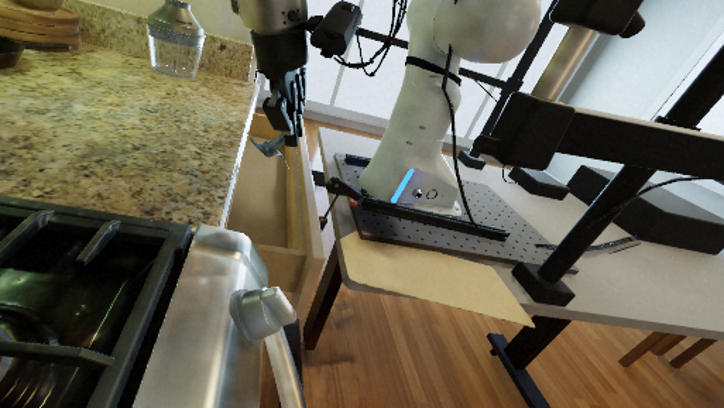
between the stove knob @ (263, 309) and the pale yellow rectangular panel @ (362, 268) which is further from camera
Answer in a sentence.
Of the stove knob @ (263, 309) and the pale yellow rectangular panel @ (362, 268), the one with the larger depth is the pale yellow rectangular panel.

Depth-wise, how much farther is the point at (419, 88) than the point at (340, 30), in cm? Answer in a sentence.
The additional distance from the camera to the point at (419, 88), beyond the point at (340, 30), is 21.8 centimeters.

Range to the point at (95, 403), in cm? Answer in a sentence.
The distance between the lens and the point at (95, 403) is 16.9 centimeters.

